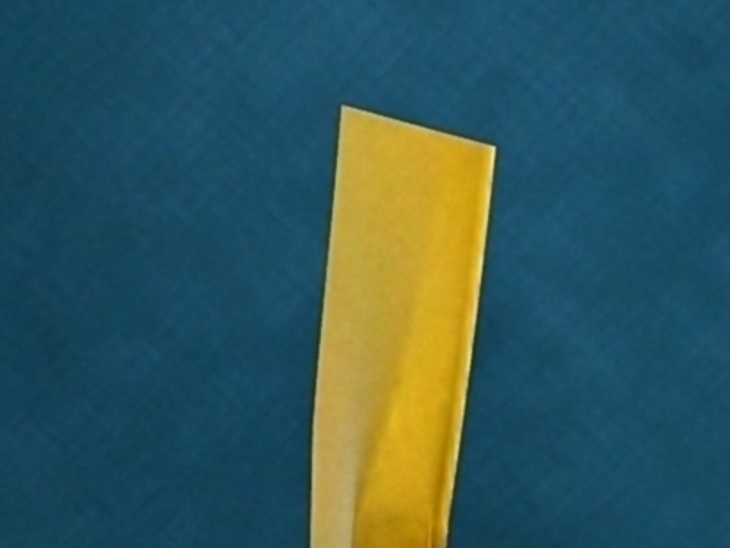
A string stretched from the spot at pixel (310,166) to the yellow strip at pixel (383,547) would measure 111 millimetres.
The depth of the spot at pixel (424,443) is 158 millimetres.
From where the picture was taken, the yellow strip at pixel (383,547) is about 152 millimetres away.
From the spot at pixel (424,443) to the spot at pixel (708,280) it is 113 millimetres.
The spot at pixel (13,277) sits 258 millimetres from the camera.
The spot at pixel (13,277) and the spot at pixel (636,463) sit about 111 millimetres from each other.
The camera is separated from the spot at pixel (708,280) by 257 millimetres.
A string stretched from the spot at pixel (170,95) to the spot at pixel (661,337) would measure 92 millimetres.
